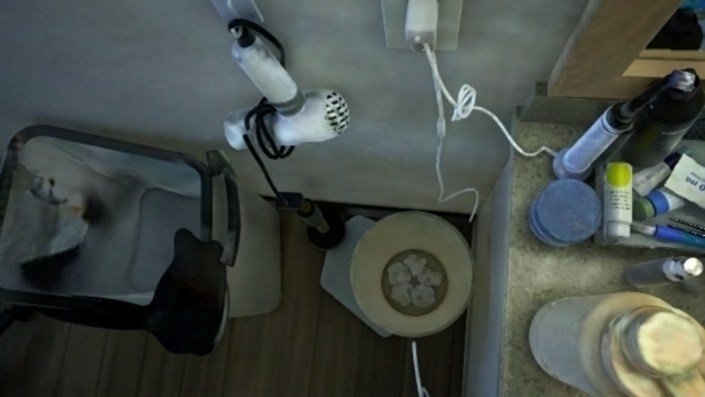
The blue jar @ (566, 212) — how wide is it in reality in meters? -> 0.080
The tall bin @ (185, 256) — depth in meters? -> 0.896
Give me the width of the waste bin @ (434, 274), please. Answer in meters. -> 0.264
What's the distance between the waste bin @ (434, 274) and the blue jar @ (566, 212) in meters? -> 0.854
